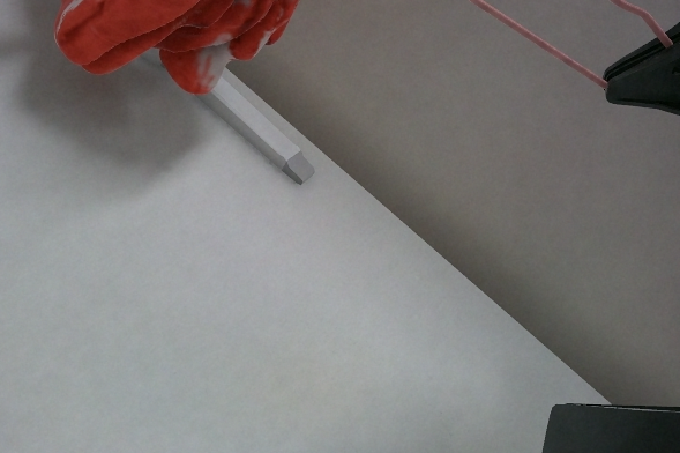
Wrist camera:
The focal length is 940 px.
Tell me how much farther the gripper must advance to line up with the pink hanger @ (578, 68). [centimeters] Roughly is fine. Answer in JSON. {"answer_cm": 38}
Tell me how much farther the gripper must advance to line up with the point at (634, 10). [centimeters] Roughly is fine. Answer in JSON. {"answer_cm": 38}
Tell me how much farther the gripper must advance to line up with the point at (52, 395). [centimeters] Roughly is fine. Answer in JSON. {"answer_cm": 31}
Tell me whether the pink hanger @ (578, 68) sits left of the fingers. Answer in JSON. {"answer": false}
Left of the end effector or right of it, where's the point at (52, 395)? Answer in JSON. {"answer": "left"}
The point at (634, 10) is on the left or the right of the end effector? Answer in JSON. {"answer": "right"}
